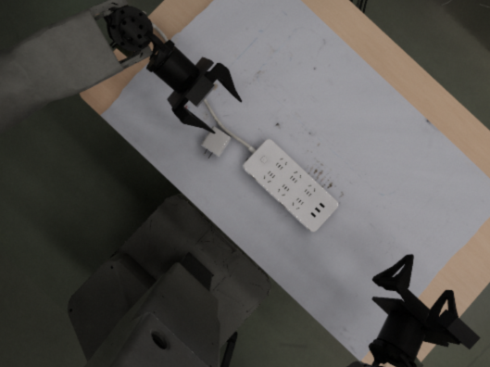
real length of the white power strip at (270, 156) (inches)? Digits only.
8.9

Do you know how wide the white power strip at (270, 156) is (inches)? Digits only.
3.4

